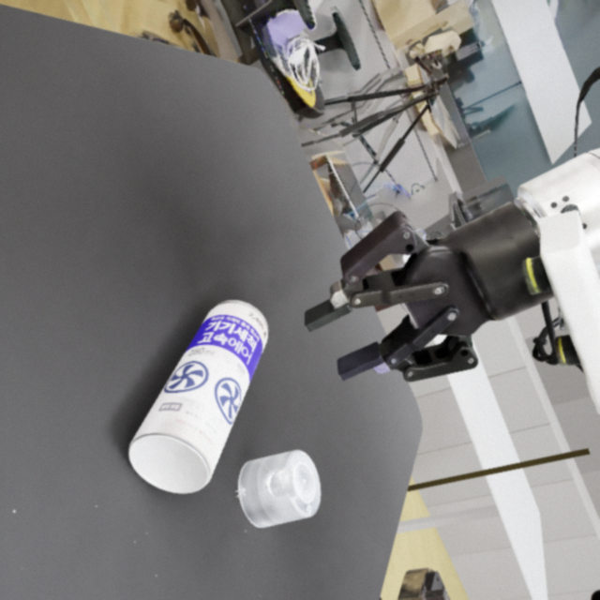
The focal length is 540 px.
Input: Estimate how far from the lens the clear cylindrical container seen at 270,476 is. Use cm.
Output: 47.2 centimeters
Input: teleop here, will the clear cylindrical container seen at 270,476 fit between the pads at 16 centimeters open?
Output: Yes
